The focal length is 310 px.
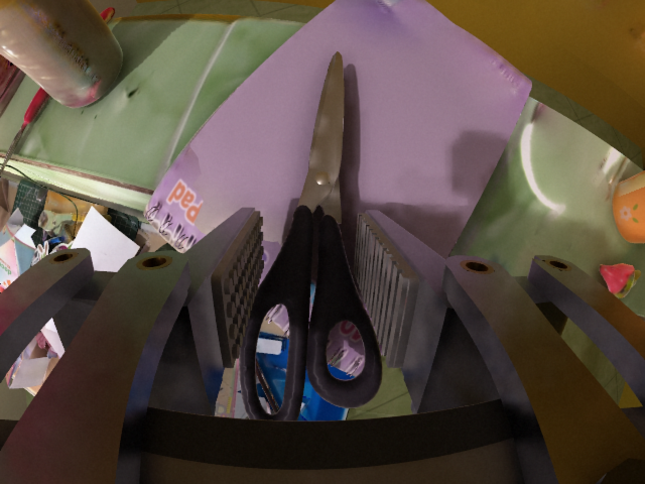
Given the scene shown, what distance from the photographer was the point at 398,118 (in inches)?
5.71

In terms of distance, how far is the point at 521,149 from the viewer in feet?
0.52

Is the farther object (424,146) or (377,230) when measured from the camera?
(424,146)

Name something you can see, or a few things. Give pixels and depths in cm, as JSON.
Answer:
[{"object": "scissors", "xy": [321, 177], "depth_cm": 11.3}, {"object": "small toy fruit", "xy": [624, 272], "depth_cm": 13.3}]

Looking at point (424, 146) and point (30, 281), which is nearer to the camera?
point (30, 281)

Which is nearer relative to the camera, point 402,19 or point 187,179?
point 187,179

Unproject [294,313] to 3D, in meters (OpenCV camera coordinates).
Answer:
(-0.009, 0.024, 0.101)

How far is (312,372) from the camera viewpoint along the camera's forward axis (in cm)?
9.7

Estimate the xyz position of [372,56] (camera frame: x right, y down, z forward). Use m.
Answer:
(0.028, -0.103, 0.151)

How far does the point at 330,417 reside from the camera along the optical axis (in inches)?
13.60

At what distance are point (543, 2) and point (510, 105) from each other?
176.3 cm

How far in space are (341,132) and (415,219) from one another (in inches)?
2.00

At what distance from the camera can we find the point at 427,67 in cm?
15.2

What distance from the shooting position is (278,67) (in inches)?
5.78

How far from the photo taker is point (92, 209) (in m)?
0.33

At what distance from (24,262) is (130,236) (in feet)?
0.65

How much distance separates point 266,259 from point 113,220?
13.55 inches

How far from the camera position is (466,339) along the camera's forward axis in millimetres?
44
